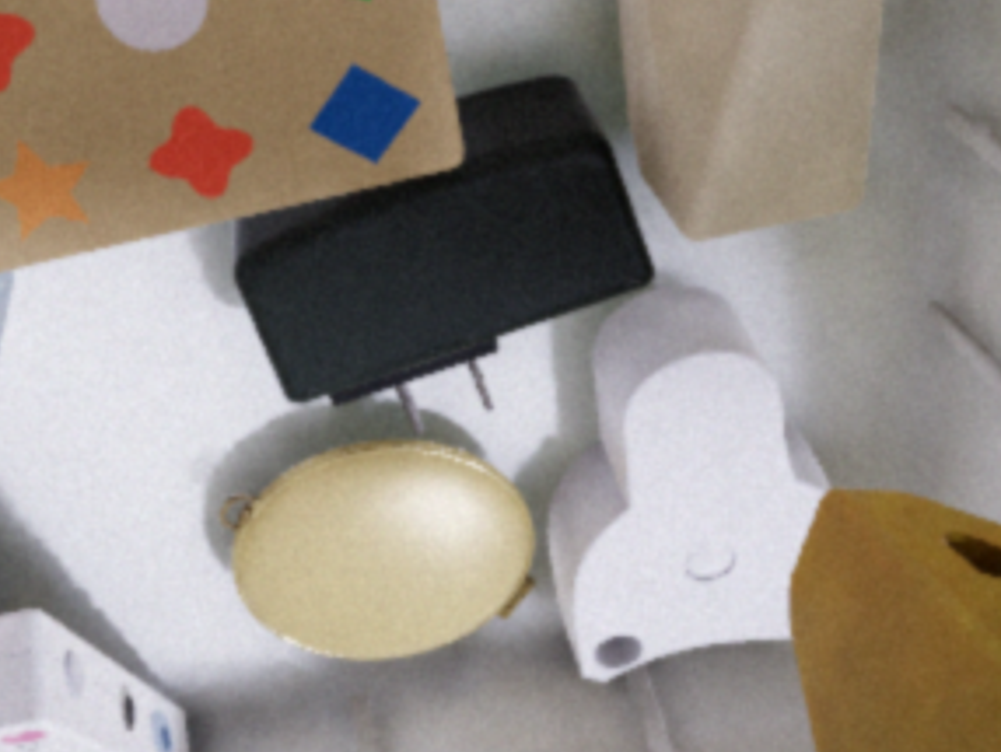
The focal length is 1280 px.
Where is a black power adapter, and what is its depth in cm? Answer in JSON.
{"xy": [446, 264], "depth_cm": 18.8}
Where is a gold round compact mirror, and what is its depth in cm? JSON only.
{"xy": [341, 554], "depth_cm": 22.9}
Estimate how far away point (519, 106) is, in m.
0.189
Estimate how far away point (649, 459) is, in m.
0.220
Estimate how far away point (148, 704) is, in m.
0.249
